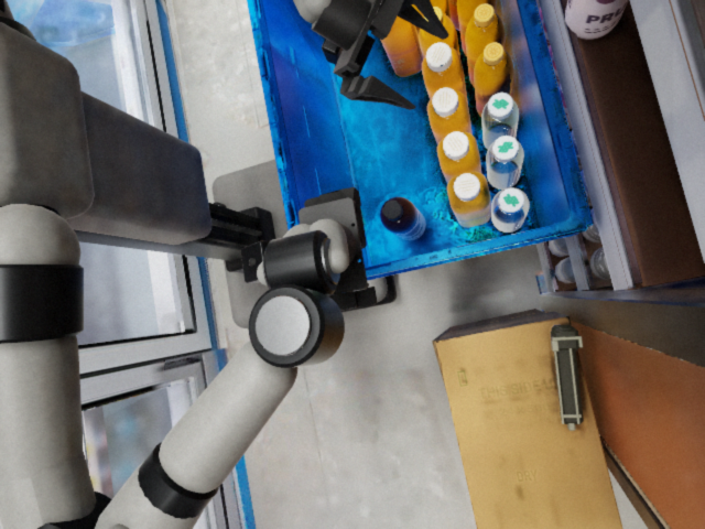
Query: The prune juice bottle @ (411, 218) is how far from the camera?
[a] 822 millimetres [b] 1684 millimetres
Result: [a] 822 millimetres
Query: what is distance of the brown cardboard box @ (522, 468) to the camera
[a] 480 millimetres [b] 724 millimetres
Result: [b] 724 millimetres
Query: Depth reading at the spot at pixel (12, 79)?
[a] 469 millimetres [b] 850 millimetres
Result: [a] 469 millimetres
Query: What's the range from the camera to the spot at pixel (506, 257)?
[a] 1342 millimetres [b] 2677 millimetres [c] 337 millimetres [d] 673 millimetres
Result: [a] 1342 millimetres
Query: In three-dimensional space, how far apart are the prune juice bottle @ (411, 218) and the brown cardboard box @ (522, 468)?
[a] 437 millimetres [b] 791 millimetres
Result: [a] 437 millimetres
Query: what depth is the spot at pixel (402, 451) at
[a] 2003 millimetres [b] 1394 millimetres [c] 4130 millimetres [d] 2876 millimetres
Result: [b] 1394 millimetres
Query: Ranking the spot at pixel (375, 230) and the spot at pixel (197, 166) by distance from the camera, which comes out farther?
[a] the spot at pixel (197, 166) [b] the spot at pixel (375, 230)
Result: [b] the spot at pixel (375, 230)
